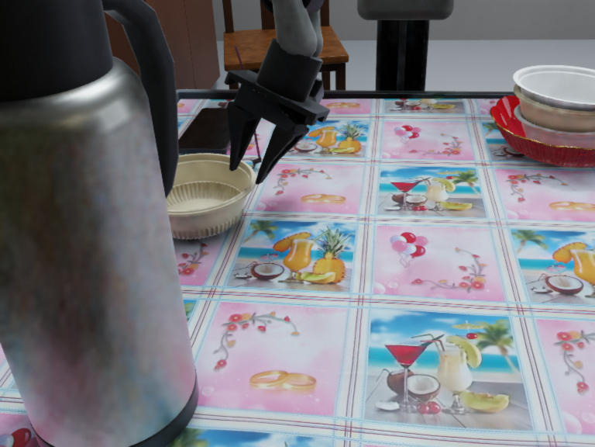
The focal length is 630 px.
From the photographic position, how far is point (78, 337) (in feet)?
1.27

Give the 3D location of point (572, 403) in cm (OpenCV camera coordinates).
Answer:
(21.2, 13.9, 48.6)

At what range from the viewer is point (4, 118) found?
12.52 inches

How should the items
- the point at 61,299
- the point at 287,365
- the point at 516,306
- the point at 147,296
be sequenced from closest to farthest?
the point at 61,299, the point at 147,296, the point at 287,365, the point at 516,306

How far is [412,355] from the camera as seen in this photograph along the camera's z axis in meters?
0.54

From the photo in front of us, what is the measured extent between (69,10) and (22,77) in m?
0.04

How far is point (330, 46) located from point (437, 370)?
183.4 cm

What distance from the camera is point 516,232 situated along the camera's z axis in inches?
27.31

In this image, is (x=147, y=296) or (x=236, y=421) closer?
(x=147, y=296)

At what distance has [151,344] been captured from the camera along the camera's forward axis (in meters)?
0.42

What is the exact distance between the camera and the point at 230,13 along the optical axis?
2377mm

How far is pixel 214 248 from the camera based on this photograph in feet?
2.27

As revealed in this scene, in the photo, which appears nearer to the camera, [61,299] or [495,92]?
[61,299]

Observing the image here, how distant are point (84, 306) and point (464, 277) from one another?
38.7cm

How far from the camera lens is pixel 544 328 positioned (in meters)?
0.56

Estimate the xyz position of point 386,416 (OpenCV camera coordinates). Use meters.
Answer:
(0.068, 0.148, 0.483)

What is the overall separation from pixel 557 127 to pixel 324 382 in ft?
1.60
